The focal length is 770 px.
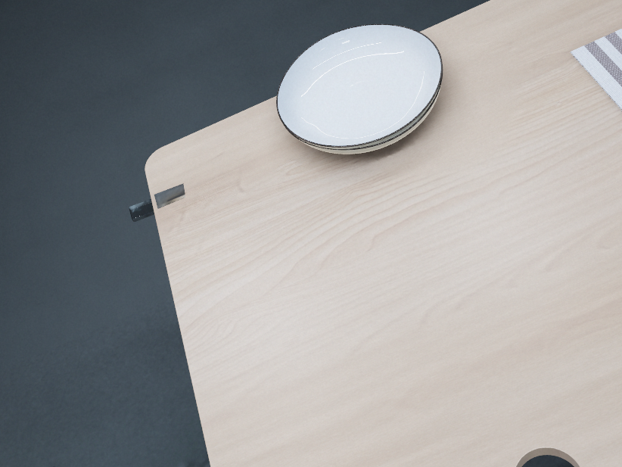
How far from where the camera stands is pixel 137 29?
2224mm

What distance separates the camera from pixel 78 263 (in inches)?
69.57

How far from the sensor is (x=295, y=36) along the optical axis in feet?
6.573

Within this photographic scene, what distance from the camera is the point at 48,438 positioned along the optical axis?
59.90 inches

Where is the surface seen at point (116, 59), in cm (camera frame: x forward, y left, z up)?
(217.2, 55.2, 49.3)

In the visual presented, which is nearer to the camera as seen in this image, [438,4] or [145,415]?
[145,415]

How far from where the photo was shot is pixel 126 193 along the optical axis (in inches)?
72.95

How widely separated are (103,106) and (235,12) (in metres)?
0.448

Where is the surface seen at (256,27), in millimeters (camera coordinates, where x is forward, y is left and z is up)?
(2071, 145, 553)

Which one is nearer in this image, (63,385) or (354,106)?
(354,106)

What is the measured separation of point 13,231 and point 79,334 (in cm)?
40.4

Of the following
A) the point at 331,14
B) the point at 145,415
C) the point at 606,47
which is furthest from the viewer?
the point at 331,14

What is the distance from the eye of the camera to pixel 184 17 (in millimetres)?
2193

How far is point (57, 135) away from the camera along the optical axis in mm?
2055

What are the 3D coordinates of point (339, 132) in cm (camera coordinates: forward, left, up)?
(82.2, -3.0, 10.7)

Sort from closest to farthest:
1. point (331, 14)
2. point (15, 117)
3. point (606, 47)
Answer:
point (606, 47) → point (331, 14) → point (15, 117)

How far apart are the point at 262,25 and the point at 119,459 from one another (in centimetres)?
118.5

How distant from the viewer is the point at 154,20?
2.227 m

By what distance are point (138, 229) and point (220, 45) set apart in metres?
0.602

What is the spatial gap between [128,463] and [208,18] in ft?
4.126

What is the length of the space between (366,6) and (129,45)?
0.694 metres

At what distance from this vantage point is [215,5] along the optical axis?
2181 mm

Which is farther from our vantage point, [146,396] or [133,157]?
[133,157]
